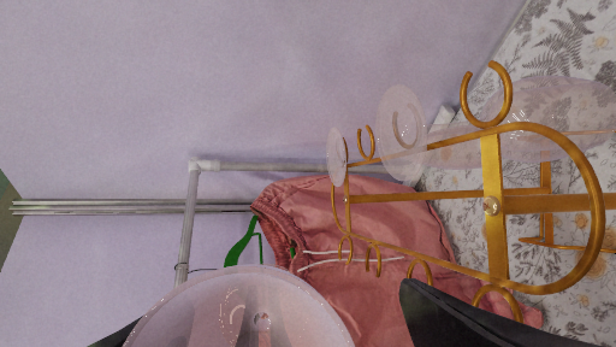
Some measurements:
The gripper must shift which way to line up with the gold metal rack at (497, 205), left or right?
For the gold metal rack at (497, 205), it's right.
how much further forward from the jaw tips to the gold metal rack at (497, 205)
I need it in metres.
0.041 metres.
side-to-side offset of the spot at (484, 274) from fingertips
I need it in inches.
About 4.0 inches right, I think.
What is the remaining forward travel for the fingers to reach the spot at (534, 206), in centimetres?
Roughly 4.3 centimetres ahead of the tips.
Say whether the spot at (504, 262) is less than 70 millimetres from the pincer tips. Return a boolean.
False
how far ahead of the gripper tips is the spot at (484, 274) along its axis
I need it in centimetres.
About 2.7 centimetres along the axis.
